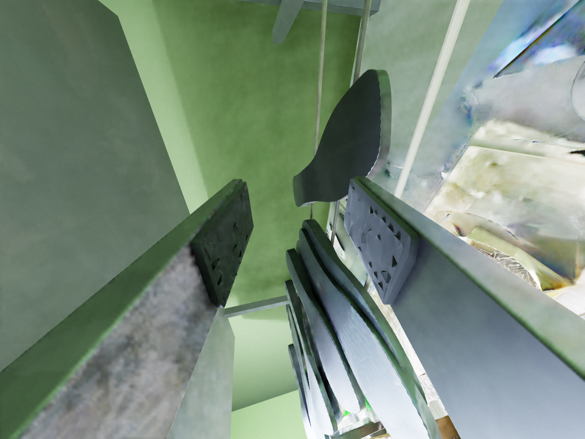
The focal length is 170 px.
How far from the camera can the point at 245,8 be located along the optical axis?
0.537 m

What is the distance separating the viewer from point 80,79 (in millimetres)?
288

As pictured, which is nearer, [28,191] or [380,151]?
[380,151]

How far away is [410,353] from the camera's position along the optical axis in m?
0.414

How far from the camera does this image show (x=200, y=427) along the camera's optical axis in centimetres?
54.6

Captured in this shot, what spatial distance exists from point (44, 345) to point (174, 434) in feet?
2.281

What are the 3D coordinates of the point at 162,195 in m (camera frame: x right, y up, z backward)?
(-0.381, 0.070, -0.497)

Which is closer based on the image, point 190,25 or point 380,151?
point 380,151

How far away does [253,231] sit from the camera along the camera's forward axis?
96.0cm

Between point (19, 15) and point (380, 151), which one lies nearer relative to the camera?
point (380, 151)

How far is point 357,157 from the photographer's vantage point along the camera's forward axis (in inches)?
5.72

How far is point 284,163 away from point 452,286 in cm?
83.2

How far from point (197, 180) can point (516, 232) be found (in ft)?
3.006

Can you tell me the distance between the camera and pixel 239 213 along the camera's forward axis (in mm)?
63

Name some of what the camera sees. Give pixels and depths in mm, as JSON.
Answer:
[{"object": "open container", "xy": [548, 281], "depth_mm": 179}, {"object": "sole", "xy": [351, 329], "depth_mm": 178}]

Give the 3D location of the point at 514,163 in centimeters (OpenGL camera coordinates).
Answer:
(28.0, 7.0, -21.4)

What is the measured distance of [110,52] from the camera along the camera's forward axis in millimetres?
364

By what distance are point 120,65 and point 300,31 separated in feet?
1.836
